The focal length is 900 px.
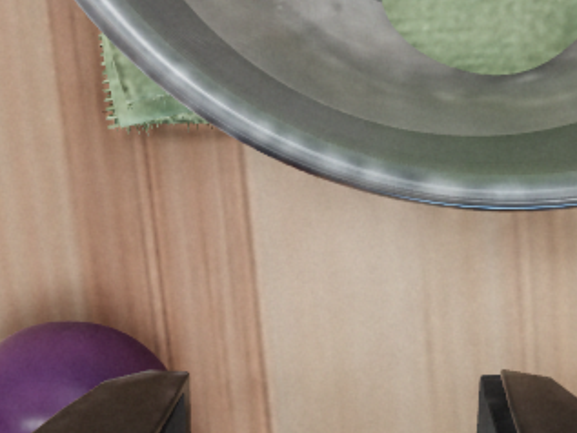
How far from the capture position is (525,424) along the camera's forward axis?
0.10 m

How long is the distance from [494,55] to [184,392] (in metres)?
0.07

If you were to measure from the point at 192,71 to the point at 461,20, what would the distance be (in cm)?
6.0

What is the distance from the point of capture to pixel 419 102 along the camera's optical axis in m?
0.14

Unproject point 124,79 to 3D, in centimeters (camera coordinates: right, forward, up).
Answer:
(-2.6, 14.6, 2.2)

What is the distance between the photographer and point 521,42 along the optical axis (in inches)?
5.59

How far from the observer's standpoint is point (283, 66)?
13.3cm

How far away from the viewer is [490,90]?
0.461ft

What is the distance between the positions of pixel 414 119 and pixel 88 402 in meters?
0.06

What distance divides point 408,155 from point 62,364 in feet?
0.24

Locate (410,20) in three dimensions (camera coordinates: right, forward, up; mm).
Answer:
(20, 144, 32)

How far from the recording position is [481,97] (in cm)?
13.9

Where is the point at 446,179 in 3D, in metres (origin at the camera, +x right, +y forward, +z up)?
(0.018, 0.100, 0.004)

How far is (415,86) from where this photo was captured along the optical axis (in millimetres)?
141

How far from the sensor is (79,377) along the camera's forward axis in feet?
0.50

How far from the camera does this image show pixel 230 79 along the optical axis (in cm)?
11.1

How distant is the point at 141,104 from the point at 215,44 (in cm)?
3.4
